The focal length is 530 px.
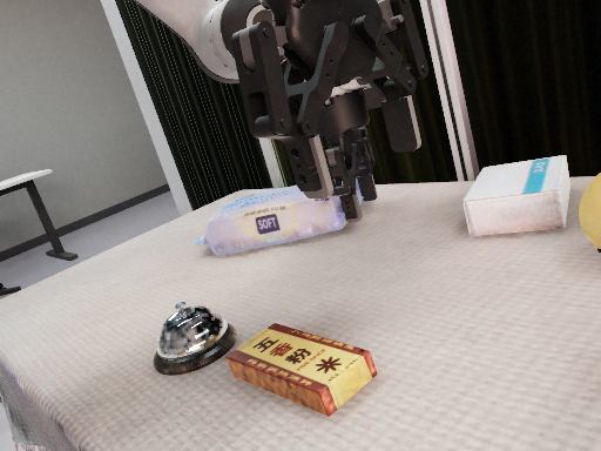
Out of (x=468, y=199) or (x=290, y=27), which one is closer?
(x=290, y=27)

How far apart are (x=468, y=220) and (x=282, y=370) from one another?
0.28 metres

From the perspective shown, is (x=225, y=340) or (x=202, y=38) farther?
(x=202, y=38)

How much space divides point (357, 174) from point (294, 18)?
0.41m

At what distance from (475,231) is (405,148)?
0.23 meters

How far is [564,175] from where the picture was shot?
570mm

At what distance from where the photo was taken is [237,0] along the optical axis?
588 millimetres

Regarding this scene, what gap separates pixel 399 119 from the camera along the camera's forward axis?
370 mm

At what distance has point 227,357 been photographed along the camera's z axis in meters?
0.43

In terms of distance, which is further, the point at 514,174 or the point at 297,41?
the point at 514,174

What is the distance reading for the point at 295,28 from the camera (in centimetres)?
29.4

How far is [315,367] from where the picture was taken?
381mm

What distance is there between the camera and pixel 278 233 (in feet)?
2.38

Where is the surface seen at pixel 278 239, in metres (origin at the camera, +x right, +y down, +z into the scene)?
(-0.030, 0.019, 0.730)

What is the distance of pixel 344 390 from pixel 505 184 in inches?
12.71

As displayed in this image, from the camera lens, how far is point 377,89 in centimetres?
37.1

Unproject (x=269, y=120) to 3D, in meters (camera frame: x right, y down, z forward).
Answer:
(-0.017, -0.057, 0.287)
